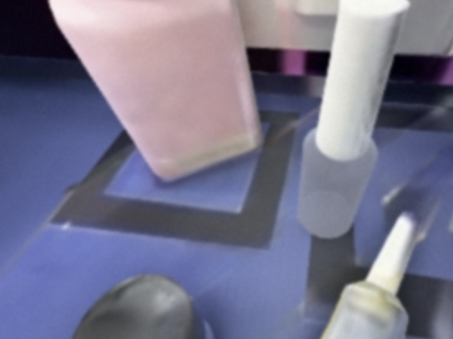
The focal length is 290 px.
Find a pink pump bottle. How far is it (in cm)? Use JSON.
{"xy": [156, 12], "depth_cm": 9.4}
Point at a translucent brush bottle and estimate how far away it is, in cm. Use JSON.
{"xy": [341, 181], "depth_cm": 9.0}
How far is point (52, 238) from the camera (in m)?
0.125
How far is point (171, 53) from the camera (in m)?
0.104
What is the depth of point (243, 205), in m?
0.132
